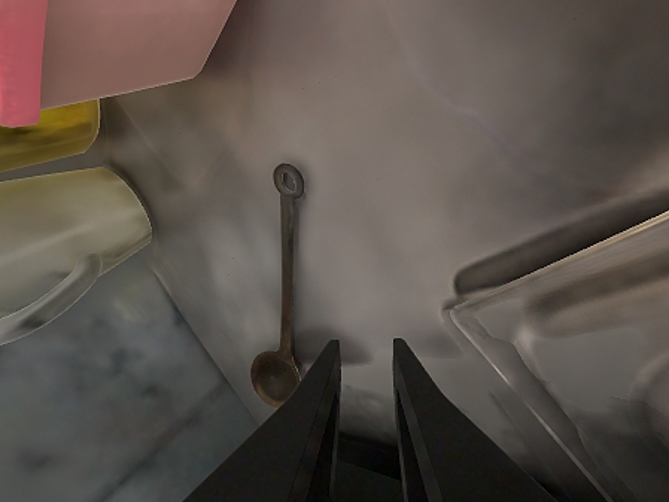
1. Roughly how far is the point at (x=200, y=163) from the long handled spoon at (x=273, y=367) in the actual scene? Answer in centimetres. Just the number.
17.0
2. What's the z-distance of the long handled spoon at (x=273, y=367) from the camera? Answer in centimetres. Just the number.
29.2
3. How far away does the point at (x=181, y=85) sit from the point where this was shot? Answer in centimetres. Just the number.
20.0
